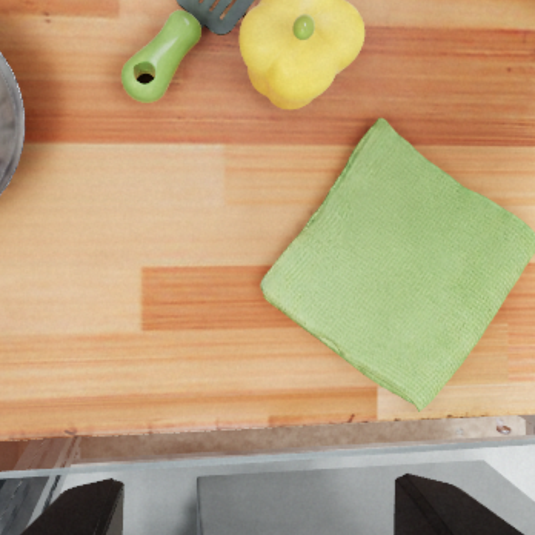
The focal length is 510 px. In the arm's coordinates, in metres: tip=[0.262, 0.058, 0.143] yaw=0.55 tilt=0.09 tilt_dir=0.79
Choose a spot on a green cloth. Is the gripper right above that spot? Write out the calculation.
Green cloth: pixel (392, 228)
Going straight down, the gripper lands at: (208, 336)
Error right in the image ~ 0.091 m
Error up in the image ~ 0.053 m
Image right, in the arm's axes = (cos(yaw), sin(yaw)) = (cos(0.55), sin(0.55)) = (0.853, 0.523)
Image up, in the arm's axes = (-sin(yaw), cos(yaw)) = (-0.523, 0.853)
Move = error right * image right + error up * image up = 0.091 * (0.853, 0.523) + 0.053 * (-0.523, 0.853) = (0.050, 0.093) m
New position = tip + move = (0.262, 0.058) + (0.050, 0.093) = (0.312, 0.151) m
Length of the move = sqrt(0.050**2 + 0.093**2) = 0.106 m
Lined up (within 0.02 m)? 0.106 >= 0.02, so no
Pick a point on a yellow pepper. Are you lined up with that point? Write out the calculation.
Yellow pepper: pixel (311, 46)
Going straight down, the gripper lands at: (208, 336)
Error right in the image ~ 0.037 m
Error up in the image ~ 0.127 m
Image right, in the arm's axes = (cos(yaw), sin(yaw)) = (cos(0.55), sin(0.55)) = (0.853, 0.523)
Image up, in the arm's axes = (-sin(yaw), cos(yaw)) = (-0.523, 0.853)
Move = error right * image right + error up * image up = 0.037 * (0.853, 0.523) + 0.127 * (-0.523, 0.853) = (-0.035, 0.128) m
New position = tip + move = (0.262, 0.058) + (-0.035, 0.128) = (0.227, 0.186) m
Length of the move = sqrt((-0.035)**2 + 0.128**2) = 0.133 m
Lined up (within 0.02 m)? 0.133 >= 0.02, so no
